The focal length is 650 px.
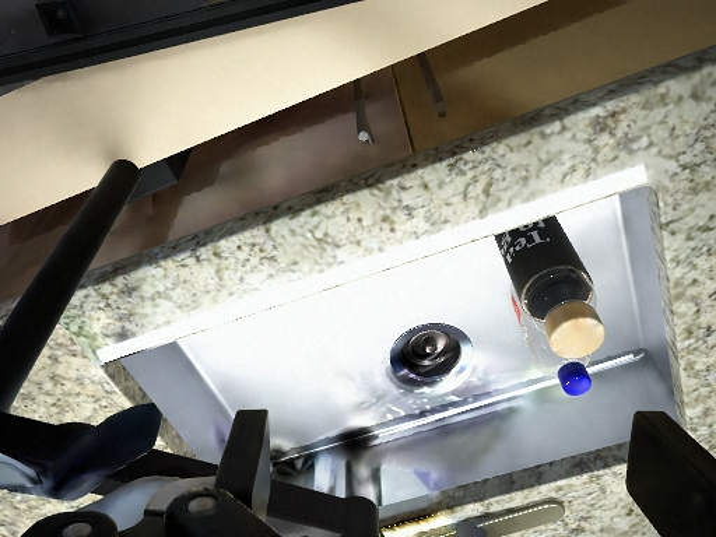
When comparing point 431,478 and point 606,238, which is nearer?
point 606,238

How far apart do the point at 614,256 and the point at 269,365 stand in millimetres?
477

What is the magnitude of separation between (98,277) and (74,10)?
0.237 meters

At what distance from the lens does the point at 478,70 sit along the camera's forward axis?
0.747 meters

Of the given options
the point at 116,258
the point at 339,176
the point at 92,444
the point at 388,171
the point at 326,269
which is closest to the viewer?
the point at 92,444

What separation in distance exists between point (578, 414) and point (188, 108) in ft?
2.115

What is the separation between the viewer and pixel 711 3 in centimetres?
66.2

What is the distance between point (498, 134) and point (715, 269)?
262 millimetres

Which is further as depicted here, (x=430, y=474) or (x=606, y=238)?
(x=430, y=474)

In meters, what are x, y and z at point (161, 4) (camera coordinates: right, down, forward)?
(-0.154, -0.206, 0.509)

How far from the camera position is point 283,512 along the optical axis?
383 mm

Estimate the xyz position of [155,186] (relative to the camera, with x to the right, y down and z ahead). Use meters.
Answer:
(-0.188, -0.076, 0.605)

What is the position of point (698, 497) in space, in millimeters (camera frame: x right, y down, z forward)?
(66, 44, 126)

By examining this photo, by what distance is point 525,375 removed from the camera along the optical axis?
0.929m

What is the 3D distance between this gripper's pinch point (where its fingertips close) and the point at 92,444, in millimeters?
245

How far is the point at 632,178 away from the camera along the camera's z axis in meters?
0.563

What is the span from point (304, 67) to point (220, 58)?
6.9cm

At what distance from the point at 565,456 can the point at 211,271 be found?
0.526 m

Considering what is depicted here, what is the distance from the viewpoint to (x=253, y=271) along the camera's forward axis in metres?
0.605

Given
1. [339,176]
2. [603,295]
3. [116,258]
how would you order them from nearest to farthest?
[339,176] < [116,258] < [603,295]

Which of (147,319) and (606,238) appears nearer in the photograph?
(147,319)

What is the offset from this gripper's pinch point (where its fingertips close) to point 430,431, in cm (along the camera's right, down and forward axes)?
(8.4, 19.9, 78.5)

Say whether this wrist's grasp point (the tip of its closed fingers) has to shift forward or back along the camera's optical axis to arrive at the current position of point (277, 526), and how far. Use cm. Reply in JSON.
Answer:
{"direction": "forward", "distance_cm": 21.7}

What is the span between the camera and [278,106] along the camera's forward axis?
56.2 cm

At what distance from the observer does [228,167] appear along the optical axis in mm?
797

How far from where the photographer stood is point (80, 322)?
0.631 m

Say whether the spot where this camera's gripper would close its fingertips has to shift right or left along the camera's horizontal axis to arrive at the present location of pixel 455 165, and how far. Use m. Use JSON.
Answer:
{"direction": "right", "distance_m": 0.061}
